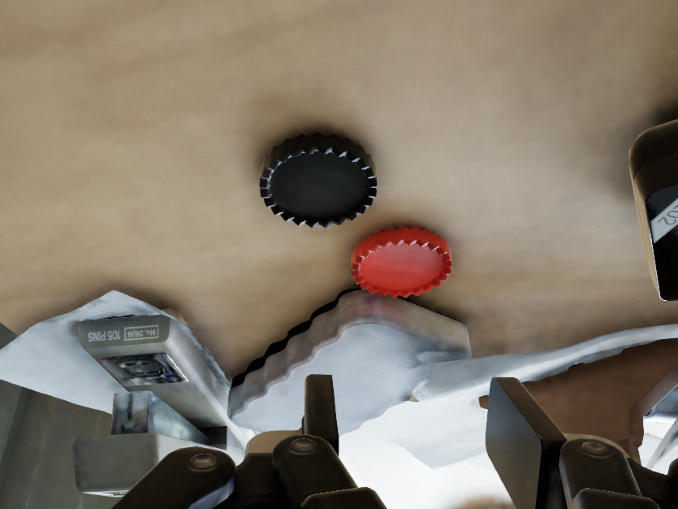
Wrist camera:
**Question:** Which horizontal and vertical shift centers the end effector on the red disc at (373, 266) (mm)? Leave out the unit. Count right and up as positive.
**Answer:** [-5, 28]

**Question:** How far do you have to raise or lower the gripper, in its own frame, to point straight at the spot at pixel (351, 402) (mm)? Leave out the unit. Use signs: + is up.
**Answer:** -40

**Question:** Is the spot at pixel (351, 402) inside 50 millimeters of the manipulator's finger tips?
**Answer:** no

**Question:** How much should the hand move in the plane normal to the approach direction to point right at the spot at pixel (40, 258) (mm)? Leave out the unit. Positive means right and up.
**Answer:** [-116, 29]

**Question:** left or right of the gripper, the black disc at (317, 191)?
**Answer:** left

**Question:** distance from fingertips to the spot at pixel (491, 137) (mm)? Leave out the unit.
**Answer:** 74

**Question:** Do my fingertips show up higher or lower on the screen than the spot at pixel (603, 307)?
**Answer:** lower

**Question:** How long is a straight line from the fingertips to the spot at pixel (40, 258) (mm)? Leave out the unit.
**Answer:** 132

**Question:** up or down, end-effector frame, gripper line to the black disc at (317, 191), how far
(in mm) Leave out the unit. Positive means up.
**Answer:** 55

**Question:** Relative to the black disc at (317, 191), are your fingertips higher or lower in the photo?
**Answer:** lower

